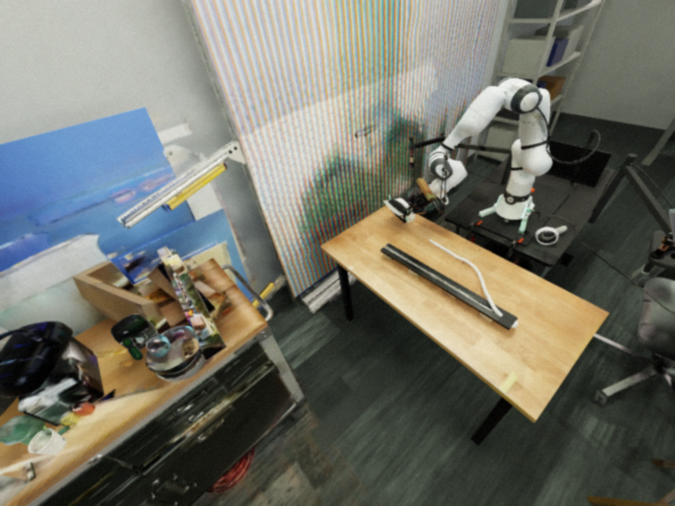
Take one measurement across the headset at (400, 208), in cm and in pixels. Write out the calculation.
Physical size ≈ 20.3 cm
Opposite edges: (388, 196), (412, 220)
Apparent size = √((412 - 388)² + (220 - 196)²) = 34 px
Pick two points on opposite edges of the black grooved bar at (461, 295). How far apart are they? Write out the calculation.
Physical size ≈ 67.8 cm
Opposite edges: (380, 248), (515, 326)
Apparent size = √((515 - 380)² + (326 - 248)²) = 156 px
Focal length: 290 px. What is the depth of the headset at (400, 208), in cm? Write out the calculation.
Depth = focal length × physical size / apparent size = 290 × 20.3 / 34 = 173.1 cm
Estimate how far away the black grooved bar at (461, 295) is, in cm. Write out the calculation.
Depth = focal length × physical size / apparent size = 290 × 67.8 / 156 = 126.0 cm
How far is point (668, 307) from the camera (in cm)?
134.0
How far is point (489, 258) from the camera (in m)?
1.467
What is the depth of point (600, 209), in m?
1.566
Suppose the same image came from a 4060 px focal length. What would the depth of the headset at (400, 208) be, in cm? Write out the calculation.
Depth = focal length × physical size / apparent size = 4060 × 20.3 / 34 = 2424.1 cm
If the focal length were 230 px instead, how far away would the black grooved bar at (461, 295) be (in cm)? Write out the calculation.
Depth = focal length × physical size / apparent size = 230 × 67.8 / 156 = 100.0 cm
